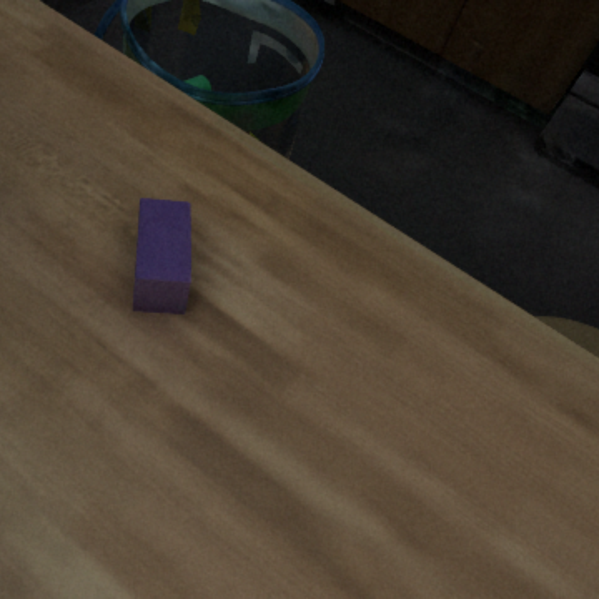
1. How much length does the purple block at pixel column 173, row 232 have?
Somewhere around 3.3 inches.
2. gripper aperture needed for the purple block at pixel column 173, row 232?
Just about 1.5 inches.
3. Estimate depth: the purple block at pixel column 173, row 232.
I'd say 18.2 inches.
